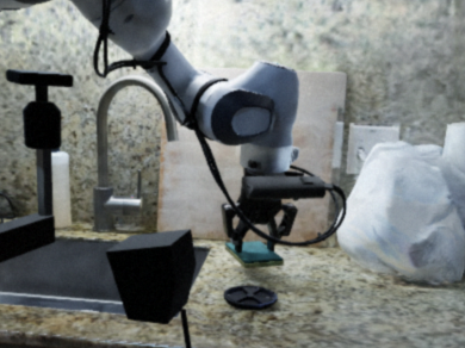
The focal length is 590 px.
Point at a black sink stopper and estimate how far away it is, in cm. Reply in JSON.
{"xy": [241, 298], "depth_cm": 97.4}
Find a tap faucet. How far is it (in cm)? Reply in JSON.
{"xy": [107, 204], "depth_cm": 134.6}
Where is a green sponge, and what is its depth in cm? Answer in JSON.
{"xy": [254, 250], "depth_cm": 110.3}
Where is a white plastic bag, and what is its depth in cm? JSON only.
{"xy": [391, 204], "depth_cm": 107.2}
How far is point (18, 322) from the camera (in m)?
0.881
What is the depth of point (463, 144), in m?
1.111
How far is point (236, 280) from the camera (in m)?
1.085
